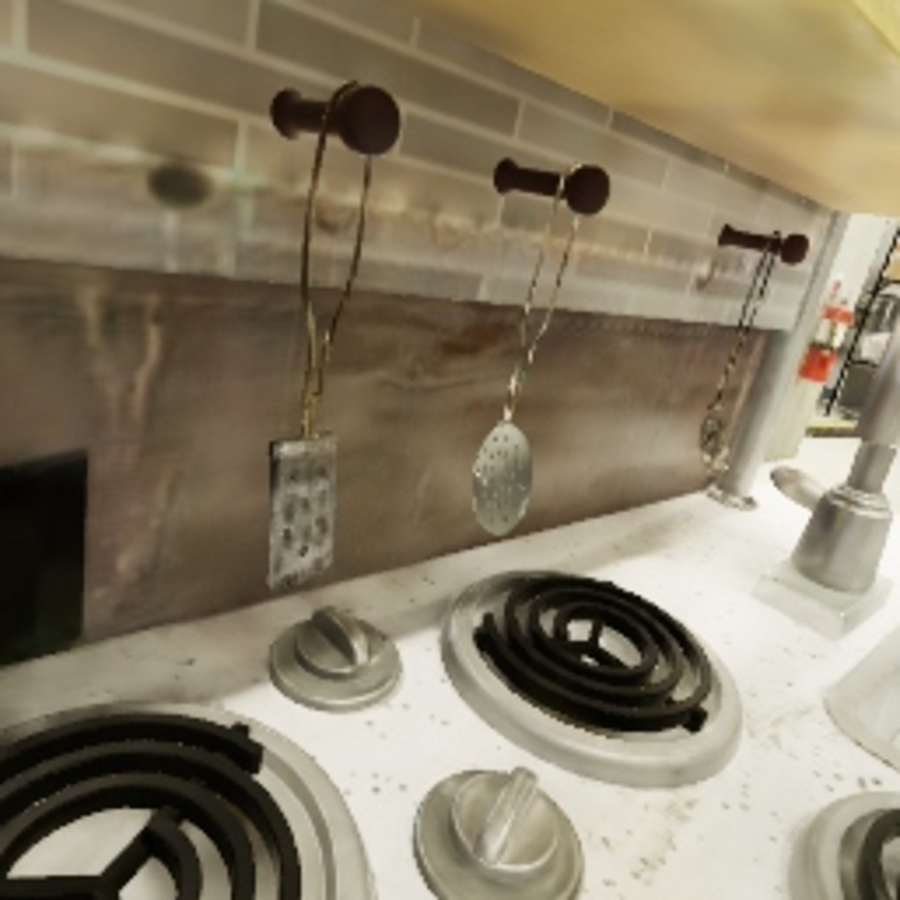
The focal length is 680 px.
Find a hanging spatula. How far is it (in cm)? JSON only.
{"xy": [302, 569], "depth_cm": 22.4}
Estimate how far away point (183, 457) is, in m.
0.251
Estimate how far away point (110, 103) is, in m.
0.175
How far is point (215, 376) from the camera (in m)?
0.248
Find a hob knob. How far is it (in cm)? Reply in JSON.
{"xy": [334, 642], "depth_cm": 26.3}
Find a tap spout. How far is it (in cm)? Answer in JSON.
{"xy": [877, 450], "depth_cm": 38.3}
